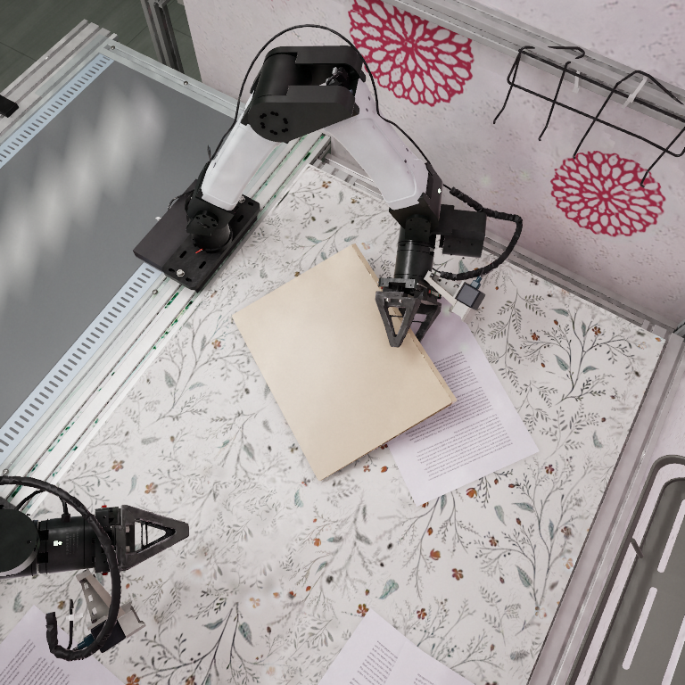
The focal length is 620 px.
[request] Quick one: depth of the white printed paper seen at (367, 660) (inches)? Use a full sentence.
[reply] The z-distance from the camera to the white printed paper seen at (367, 660) is 32.4 inches.
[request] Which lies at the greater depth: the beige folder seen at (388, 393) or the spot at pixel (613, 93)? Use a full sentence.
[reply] Ranking the beige folder seen at (388, 393) and the spot at pixel (613, 93) by depth, the farther comes out as the beige folder seen at (388, 393).
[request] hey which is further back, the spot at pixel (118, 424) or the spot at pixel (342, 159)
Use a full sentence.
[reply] Of the spot at pixel (118, 424) and the spot at pixel (342, 159), the one with the larger depth is the spot at pixel (342, 159).
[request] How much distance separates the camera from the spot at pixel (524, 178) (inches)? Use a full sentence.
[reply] The camera is separated from the spot at pixel (524, 178) by 39.8 inches.
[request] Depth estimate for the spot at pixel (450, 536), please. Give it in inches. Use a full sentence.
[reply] Along the camera's viewing axis, the spot at pixel (450, 536) is 35.2 inches out.
